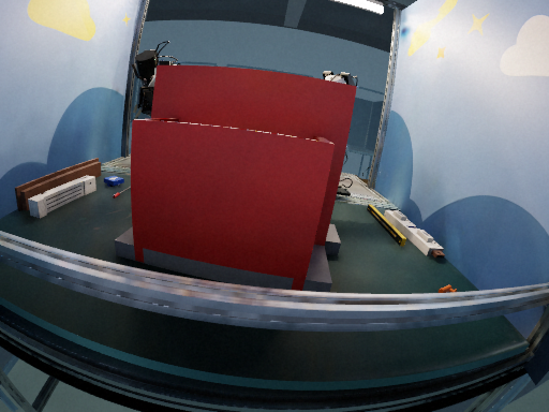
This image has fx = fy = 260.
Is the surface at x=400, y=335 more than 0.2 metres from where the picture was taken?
yes
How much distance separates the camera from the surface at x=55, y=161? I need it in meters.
roughly 0.649 metres
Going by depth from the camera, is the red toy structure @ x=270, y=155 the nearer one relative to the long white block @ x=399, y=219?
yes
